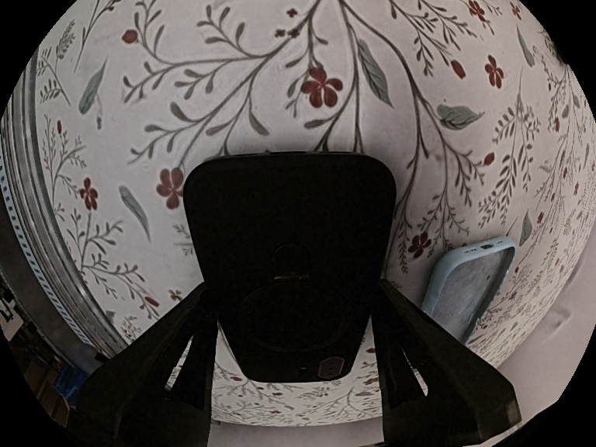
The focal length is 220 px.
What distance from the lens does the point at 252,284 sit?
0.083m

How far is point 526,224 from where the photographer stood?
99 millimetres

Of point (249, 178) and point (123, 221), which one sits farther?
point (123, 221)

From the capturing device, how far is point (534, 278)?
0.440ft

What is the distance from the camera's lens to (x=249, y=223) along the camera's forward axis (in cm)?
7.1

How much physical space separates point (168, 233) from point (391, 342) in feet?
0.384

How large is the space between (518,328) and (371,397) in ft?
0.918

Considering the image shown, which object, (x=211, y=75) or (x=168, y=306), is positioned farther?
(x=168, y=306)

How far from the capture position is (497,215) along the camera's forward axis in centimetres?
9.5

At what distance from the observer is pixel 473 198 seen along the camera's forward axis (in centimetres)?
8.9

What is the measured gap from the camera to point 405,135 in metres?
0.076

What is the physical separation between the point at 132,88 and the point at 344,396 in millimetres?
331

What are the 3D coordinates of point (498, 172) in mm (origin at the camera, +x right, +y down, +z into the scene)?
(113, -29, 82)

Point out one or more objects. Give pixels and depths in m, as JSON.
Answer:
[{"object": "light blue phone case", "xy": [464, 288], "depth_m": 0.116}, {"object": "black phone case", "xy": [287, 290], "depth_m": 0.085}]

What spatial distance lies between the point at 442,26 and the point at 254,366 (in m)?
0.208

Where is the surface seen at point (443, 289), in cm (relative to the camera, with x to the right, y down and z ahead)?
(9.4, 4.3, 11.3)

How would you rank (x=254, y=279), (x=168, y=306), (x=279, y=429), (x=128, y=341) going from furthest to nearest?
(x=279, y=429) → (x=128, y=341) → (x=168, y=306) → (x=254, y=279)

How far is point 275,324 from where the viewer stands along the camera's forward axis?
0.094 metres
